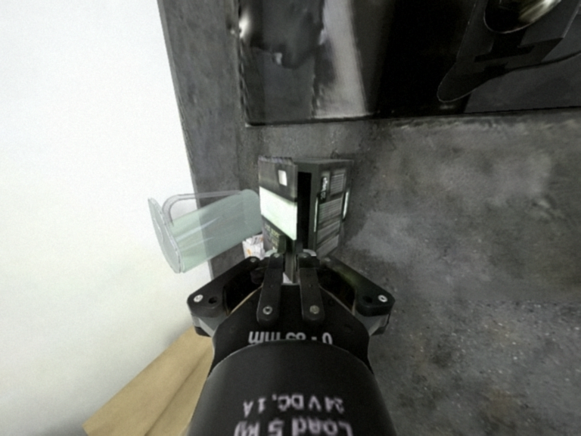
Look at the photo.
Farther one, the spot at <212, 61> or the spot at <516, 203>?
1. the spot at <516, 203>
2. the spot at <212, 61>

2

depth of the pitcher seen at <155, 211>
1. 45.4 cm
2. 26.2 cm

2

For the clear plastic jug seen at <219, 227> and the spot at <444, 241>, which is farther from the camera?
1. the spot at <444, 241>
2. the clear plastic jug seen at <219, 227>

2

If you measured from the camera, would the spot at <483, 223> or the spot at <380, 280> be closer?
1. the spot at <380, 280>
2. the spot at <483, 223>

2

